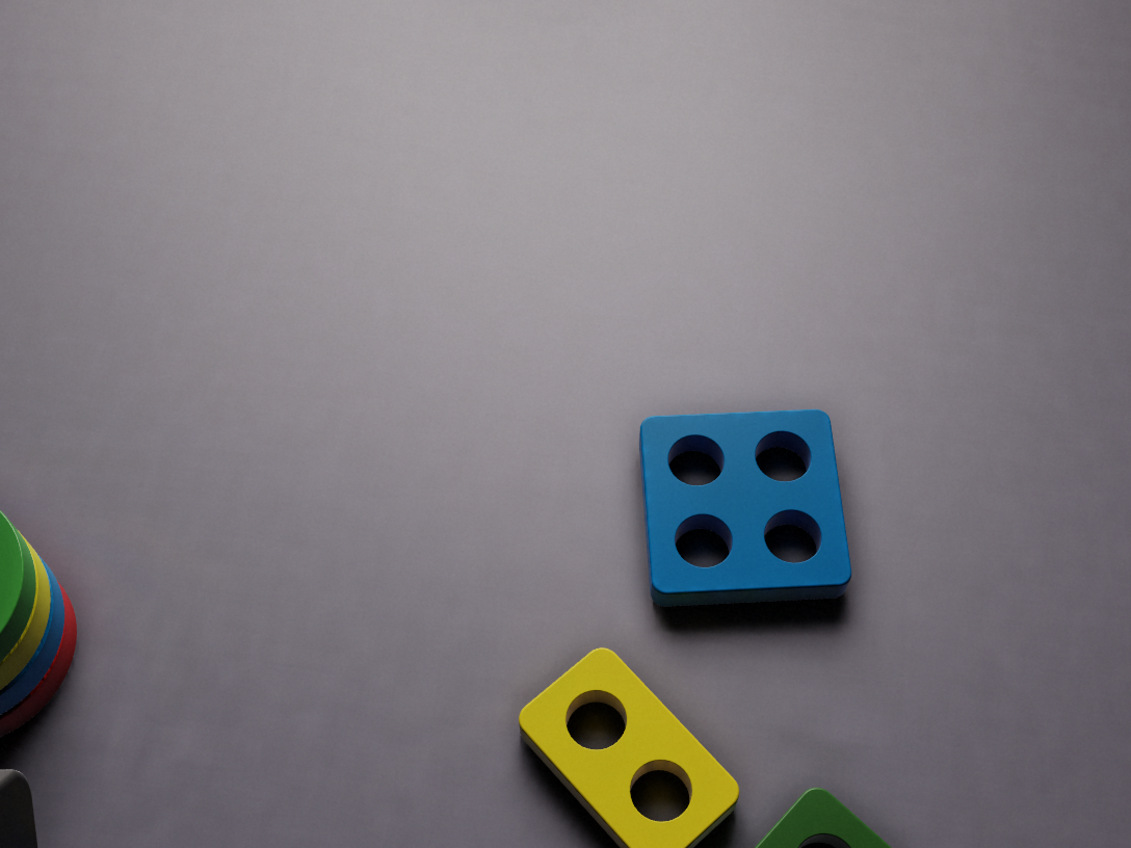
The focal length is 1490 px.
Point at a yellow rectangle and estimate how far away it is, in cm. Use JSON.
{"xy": [660, 843], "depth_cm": 30.2}
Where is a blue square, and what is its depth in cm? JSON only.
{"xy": [739, 435], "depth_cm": 34.2}
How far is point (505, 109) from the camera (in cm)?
39.0
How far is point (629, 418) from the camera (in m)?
0.353
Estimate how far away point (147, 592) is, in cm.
33.0
